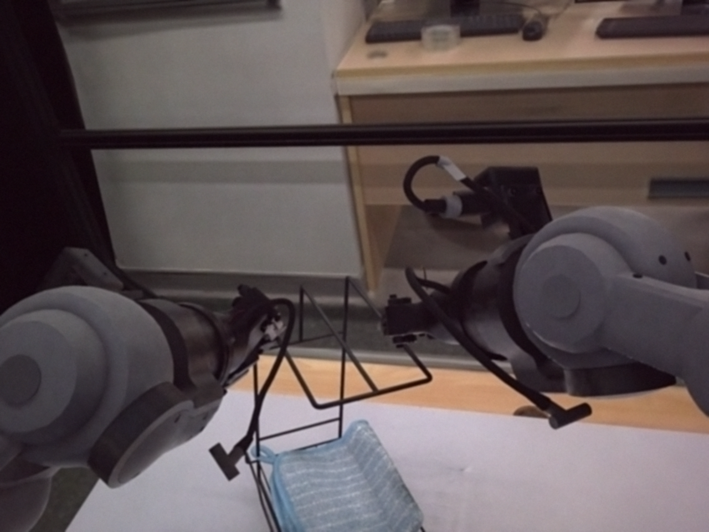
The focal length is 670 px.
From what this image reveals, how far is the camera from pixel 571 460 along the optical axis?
82.2 cm

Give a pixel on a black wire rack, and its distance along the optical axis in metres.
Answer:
(302, 383), 0.560 metres

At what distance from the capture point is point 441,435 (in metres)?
0.88

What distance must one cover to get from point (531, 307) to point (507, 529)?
486mm

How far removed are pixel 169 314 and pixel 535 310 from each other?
0.702 ft

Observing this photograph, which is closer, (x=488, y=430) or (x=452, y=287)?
(x=452, y=287)

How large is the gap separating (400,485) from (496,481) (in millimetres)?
170

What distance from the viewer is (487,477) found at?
32.17 inches

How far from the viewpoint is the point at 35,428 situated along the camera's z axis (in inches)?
12.21

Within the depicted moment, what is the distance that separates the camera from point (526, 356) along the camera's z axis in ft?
1.38

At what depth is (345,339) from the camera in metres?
0.76

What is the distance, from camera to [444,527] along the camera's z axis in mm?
770

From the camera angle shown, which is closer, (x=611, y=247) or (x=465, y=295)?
(x=611, y=247)

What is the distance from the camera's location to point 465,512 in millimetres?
782

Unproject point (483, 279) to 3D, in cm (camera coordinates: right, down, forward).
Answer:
(8.4, 0.8, 43.6)

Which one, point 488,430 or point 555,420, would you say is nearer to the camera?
point 555,420

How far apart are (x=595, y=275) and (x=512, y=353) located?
107 millimetres

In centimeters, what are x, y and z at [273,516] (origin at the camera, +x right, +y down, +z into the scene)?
(-9.1, 28.2, 75.8)
